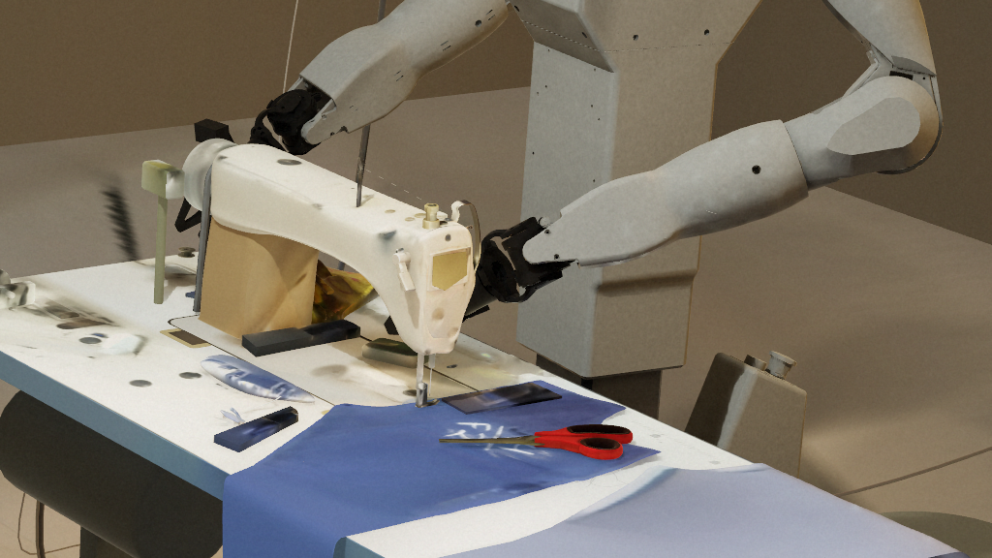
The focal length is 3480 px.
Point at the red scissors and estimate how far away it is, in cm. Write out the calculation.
Position in the image: (603, 444)
Edges: (439, 442), (630, 442)
Apparent span = 630 - 439 = 191 px
Real span ≈ 21.5 cm
Depth = focal length * real span / apparent span = 3480 * 21.5 / 191 = 391.7 cm
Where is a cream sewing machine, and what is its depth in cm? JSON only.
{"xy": [303, 201], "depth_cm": 400.3}
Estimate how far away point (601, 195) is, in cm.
394.8
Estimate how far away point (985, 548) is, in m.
4.513
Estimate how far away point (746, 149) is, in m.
3.948
